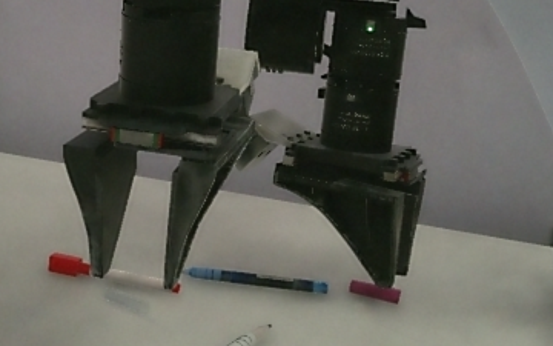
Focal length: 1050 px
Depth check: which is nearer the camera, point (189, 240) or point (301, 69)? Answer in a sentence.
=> I'd say point (189, 240).
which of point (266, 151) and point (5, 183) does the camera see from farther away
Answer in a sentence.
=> Point (5, 183) is more distant.
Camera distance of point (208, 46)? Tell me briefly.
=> Roughly 0.600 m from the viewpoint.
